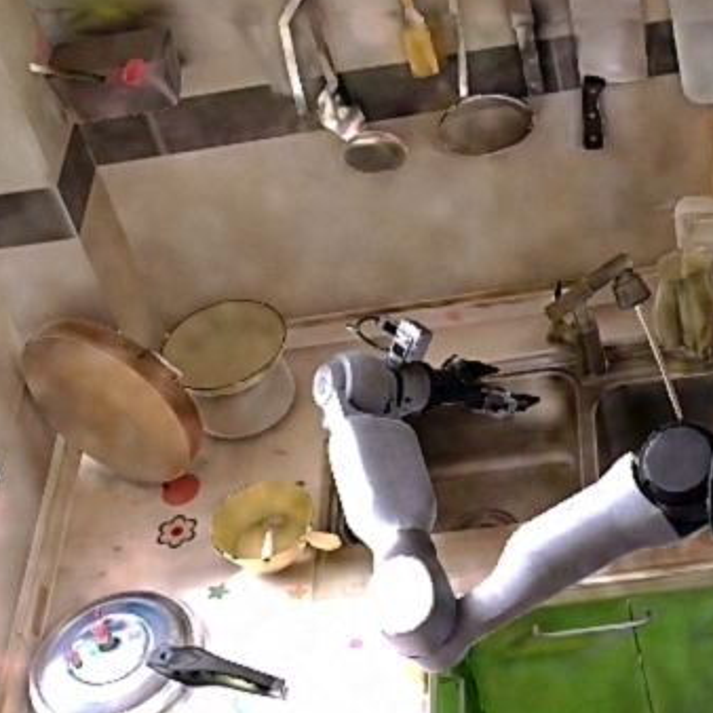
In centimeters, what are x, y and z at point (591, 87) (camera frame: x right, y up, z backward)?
(34.3, 39.3, -269.4)

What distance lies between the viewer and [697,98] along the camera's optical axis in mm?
2700

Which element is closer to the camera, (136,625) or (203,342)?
(136,625)

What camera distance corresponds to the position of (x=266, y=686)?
2.54 m

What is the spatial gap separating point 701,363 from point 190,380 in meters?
0.80

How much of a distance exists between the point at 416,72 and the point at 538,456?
0.70 metres

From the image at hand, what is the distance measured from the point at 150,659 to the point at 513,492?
707 mm

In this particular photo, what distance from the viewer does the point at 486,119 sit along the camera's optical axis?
108.42 inches

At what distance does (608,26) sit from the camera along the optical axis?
8.661 ft

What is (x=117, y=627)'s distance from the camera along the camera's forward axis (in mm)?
2651

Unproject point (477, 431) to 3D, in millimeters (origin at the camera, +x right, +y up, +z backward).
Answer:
(197, -122, -3026)

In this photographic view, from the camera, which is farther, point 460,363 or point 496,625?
point 460,363

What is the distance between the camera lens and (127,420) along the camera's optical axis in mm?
2814

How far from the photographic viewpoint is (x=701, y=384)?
2.86 meters

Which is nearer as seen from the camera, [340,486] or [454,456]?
[340,486]

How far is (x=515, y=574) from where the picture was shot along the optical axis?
2094 millimetres

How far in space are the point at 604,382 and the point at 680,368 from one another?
4.74 inches
